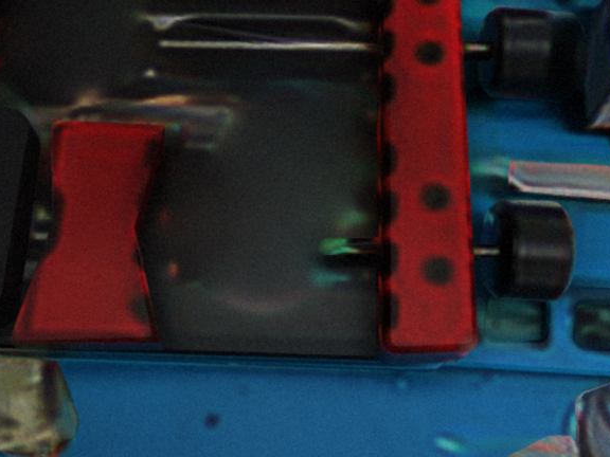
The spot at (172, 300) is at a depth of 0.133 m.
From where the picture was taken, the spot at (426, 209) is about 0.127 m away.
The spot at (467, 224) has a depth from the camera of 0.127 m.
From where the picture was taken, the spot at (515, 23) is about 0.143 m away.
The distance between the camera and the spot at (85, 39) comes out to 0.148 m.
